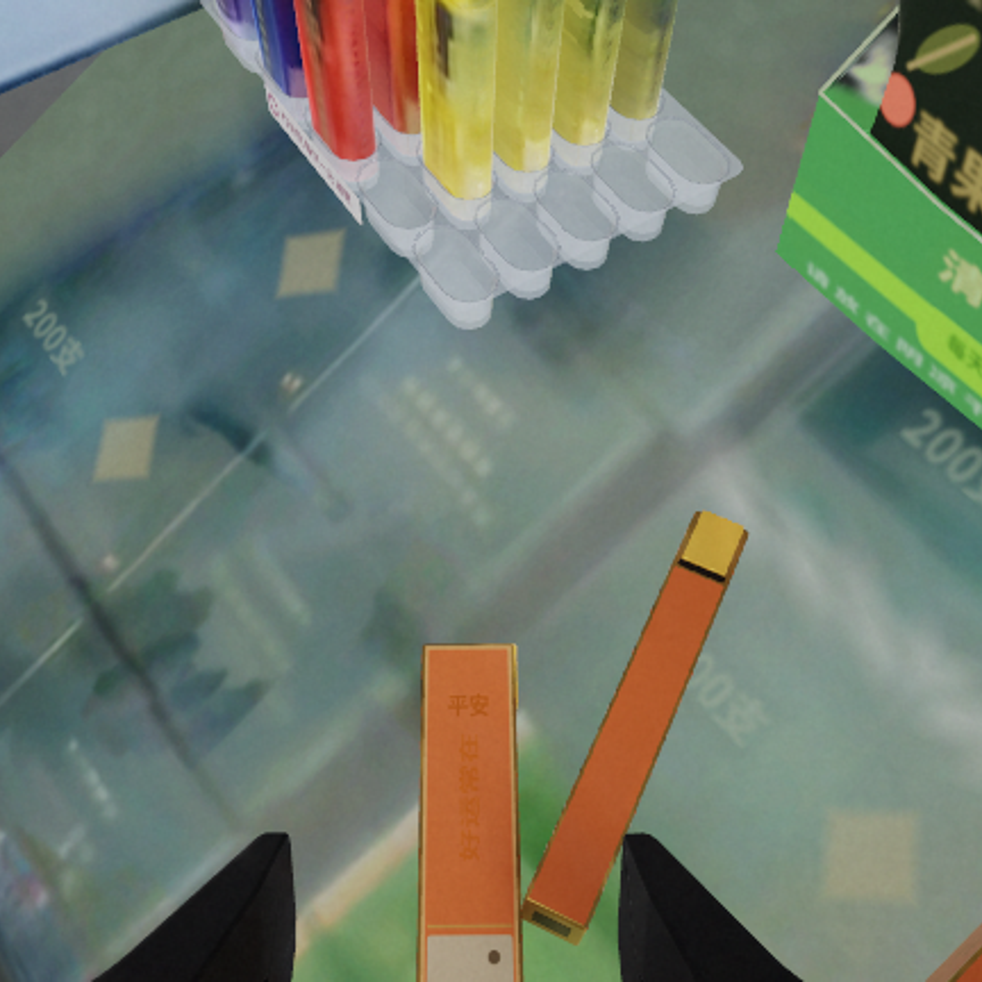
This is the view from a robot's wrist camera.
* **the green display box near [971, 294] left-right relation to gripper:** Right.
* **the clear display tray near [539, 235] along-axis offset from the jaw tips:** 17 cm.
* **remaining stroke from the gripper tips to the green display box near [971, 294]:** 13 cm.
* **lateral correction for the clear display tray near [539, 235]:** Right.
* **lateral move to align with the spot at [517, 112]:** Right 1 cm.
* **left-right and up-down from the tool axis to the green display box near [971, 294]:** Right 10 cm and up 3 cm.
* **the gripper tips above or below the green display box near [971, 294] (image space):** Below.
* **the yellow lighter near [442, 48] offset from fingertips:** Left 1 cm, up 8 cm and forward 16 cm.
